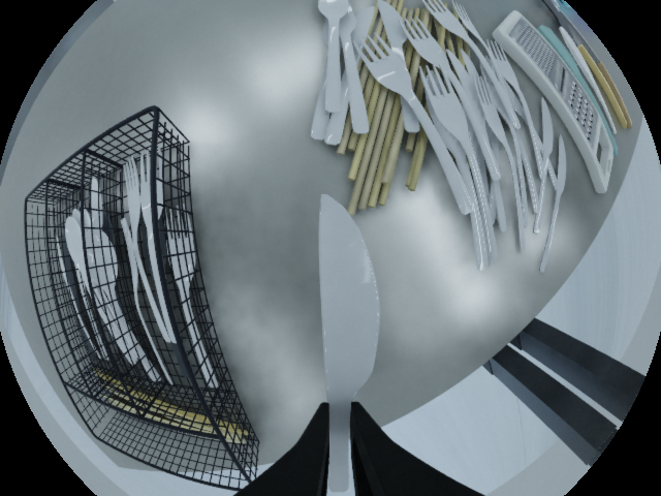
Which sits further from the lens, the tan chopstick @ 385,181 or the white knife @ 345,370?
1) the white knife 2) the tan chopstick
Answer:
2
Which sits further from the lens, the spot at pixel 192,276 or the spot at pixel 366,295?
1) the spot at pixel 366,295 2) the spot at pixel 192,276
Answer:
2
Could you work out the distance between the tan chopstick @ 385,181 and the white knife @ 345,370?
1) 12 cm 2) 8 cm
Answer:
1
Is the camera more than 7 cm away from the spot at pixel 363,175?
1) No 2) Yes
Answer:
2
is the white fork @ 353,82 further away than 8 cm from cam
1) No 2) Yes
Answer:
2
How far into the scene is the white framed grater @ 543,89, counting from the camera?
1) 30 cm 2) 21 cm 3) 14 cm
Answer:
3
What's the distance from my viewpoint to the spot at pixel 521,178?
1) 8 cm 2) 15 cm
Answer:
2
